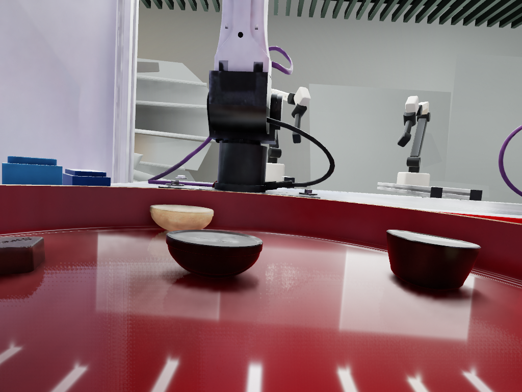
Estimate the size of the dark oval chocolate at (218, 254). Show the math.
Actual span ≈ 3.3 cm
Opposite edges: (168, 251), (258, 257)
Span in pixels = sqrt((258 - 168)^2 + (257 - 251)^2) = 90 px
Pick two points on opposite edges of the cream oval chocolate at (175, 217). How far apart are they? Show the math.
Actual span ≈ 3.7 cm
Opposite edges: (151, 217), (211, 217)
Span in pixels = 211 - 151 = 60 px
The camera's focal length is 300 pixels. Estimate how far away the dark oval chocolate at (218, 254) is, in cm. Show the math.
Depth = focal length * actual span / span in pixels = 300 * 3.3 / 90 = 11.0 cm
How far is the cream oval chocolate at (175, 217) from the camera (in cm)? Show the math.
Depth = focal length * actual span / span in pixels = 300 * 3.7 / 60 = 18.5 cm
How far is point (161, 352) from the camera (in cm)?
6.5
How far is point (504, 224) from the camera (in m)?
0.137
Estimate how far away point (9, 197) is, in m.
0.155
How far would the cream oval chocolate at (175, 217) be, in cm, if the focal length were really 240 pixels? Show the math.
Depth = focal length * actual span / span in pixels = 240 * 3.7 / 60 = 14.8 cm
